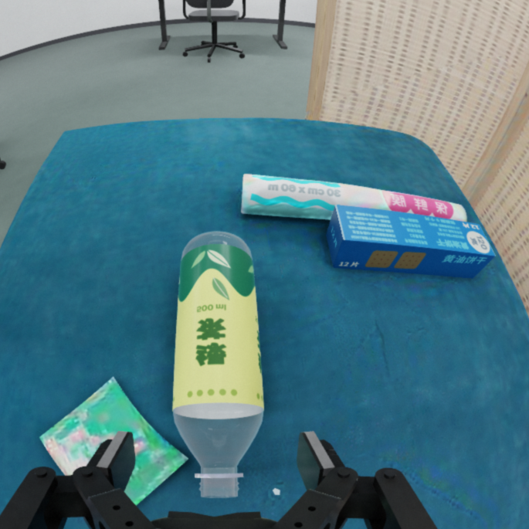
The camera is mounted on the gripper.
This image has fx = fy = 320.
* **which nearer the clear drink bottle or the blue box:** clear drink bottle
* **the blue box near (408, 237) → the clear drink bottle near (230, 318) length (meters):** 0.215
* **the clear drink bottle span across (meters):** 0.063
